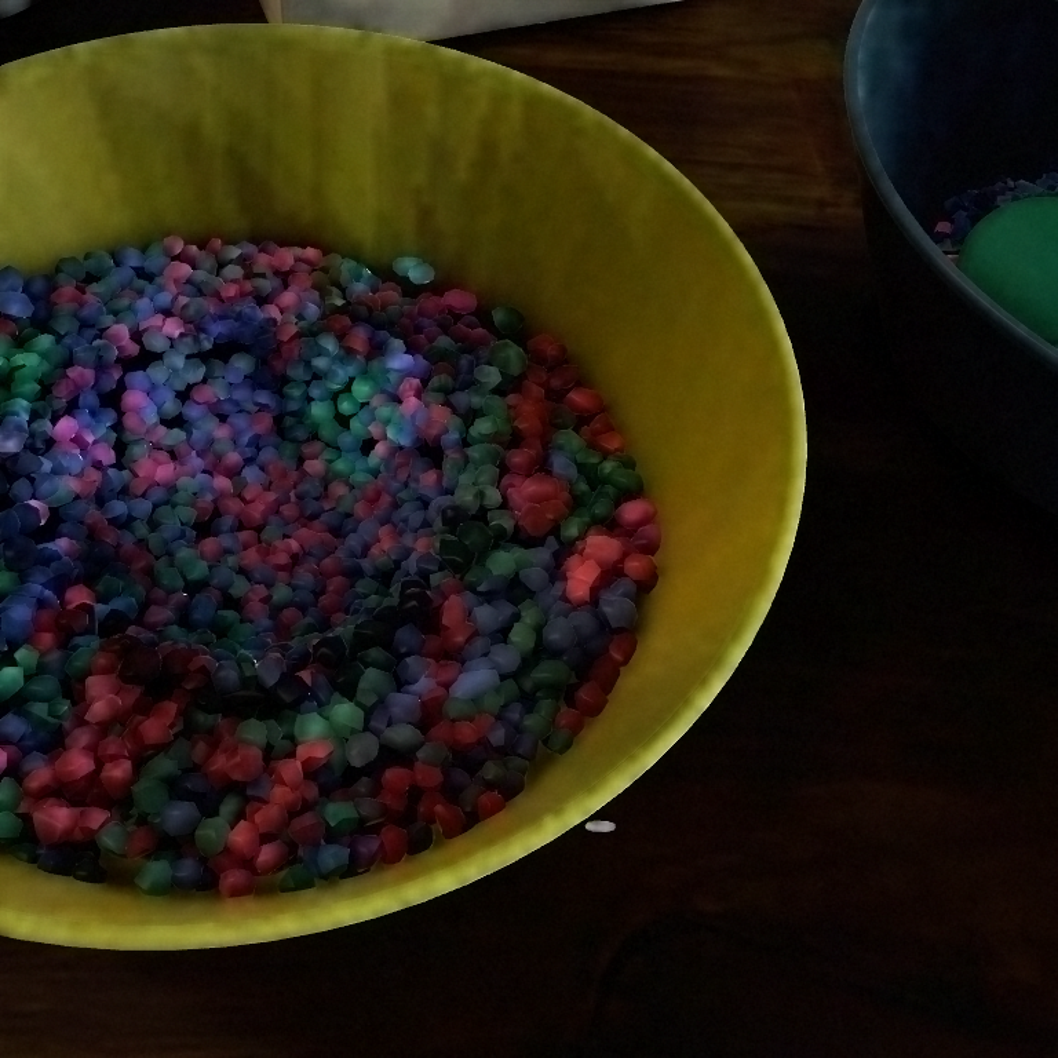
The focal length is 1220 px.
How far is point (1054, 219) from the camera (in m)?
0.224
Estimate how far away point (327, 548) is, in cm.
22.5
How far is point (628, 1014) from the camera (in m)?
0.203
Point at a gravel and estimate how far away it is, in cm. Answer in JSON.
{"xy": [109, 509], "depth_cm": 21.7}
